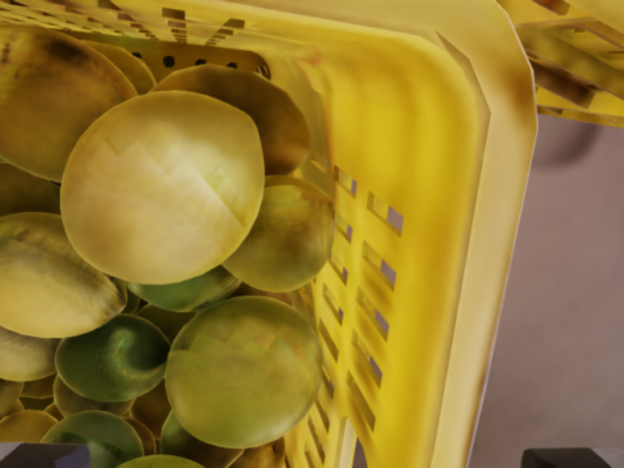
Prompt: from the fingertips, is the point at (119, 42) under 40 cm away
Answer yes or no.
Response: yes

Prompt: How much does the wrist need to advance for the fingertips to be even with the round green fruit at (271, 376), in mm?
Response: Approx. 93 mm.

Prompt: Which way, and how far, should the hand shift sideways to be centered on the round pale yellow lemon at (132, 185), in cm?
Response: Probably 4.4 cm left.

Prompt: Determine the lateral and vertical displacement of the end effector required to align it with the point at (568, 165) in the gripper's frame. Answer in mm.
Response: Shift 210 mm right and 69 mm up.

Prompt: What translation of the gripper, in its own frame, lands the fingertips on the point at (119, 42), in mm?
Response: It's 116 mm left, 137 mm up and 232 mm forward in the gripper's frame.

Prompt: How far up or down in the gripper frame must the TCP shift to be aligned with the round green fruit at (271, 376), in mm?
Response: It's 16 mm down.

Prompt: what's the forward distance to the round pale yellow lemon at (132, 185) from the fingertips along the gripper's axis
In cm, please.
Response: I'd say 4.4 cm.

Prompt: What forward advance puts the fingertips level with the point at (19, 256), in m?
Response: The point at (19, 256): 0.102 m.

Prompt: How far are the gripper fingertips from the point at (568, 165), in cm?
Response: My estimate: 41.1 cm.

